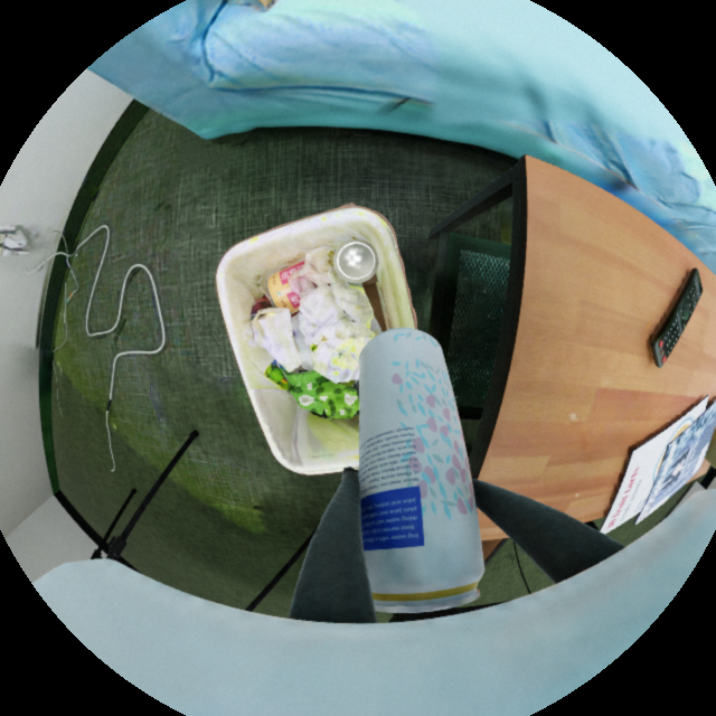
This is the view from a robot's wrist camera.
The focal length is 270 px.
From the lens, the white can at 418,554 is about 8.0 centimetres away.
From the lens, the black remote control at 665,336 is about 17.9 centimetres away.
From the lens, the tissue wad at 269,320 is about 34.2 centimetres away.
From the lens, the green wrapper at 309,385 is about 41.9 centimetres away.
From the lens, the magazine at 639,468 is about 23.8 centimetres away.
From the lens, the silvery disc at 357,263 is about 34.2 centimetres away.
